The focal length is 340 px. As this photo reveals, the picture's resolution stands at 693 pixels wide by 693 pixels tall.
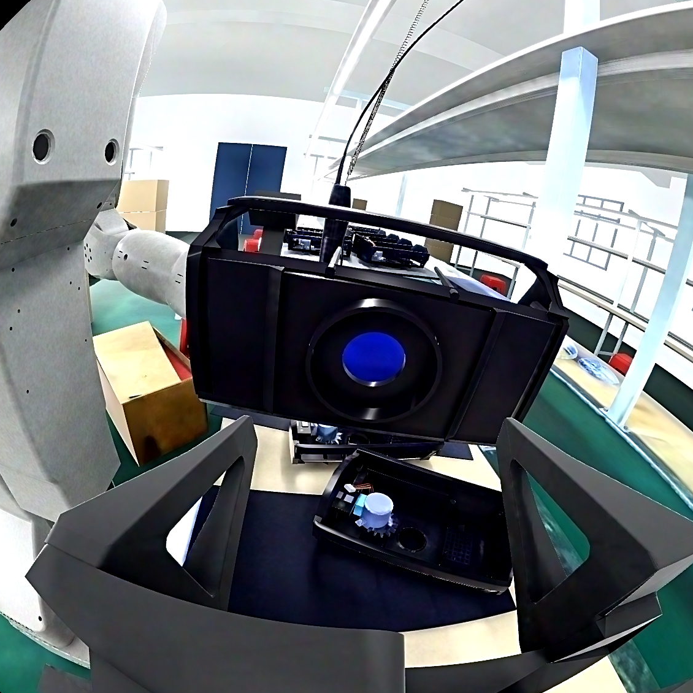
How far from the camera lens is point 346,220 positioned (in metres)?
0.161

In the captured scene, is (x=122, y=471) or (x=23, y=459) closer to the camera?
(x=23, y=459)

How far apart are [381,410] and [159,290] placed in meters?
0.394

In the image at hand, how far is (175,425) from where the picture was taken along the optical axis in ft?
4.141

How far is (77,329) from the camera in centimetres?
36.0

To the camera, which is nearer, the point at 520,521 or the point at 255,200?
the point at 520,521

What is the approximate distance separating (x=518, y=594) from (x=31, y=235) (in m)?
0.443

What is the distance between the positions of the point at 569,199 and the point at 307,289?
0.406 metres

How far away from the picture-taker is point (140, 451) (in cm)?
114.0

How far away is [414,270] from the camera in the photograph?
3.139 ft

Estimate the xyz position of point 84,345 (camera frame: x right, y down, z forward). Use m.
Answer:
(-0.371, -0.006, 0.380)

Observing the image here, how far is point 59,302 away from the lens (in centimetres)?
31.2

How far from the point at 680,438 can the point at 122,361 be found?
2.006 m

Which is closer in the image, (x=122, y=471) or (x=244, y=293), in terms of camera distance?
(x=244, y=293)

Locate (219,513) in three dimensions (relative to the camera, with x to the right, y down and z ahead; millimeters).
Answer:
(-42, 54, 96)

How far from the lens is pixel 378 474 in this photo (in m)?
0.342

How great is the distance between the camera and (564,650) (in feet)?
0.148
